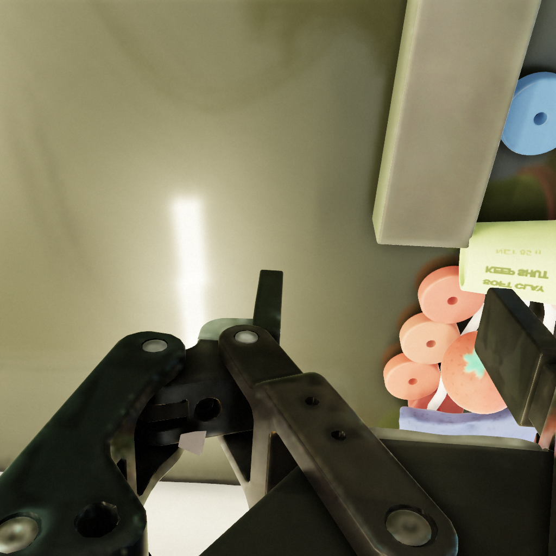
The point at column 244, row 16 vs the red disc located at column 440, row 289, which is nearer the lens?
the point at column 244, row 16

Find the distance between the point at column 108, row 516 and the camera. Use m. Roughly is fine.
0.08 m

How far does the camera sit from the point at column 251, row 244? Use m. Roughly is fine.
0.31 m

Say how much deeper the point at column 194, row 500 sits than the point at column 518, row 385. Use m. Roughly is fine.
0.29 m

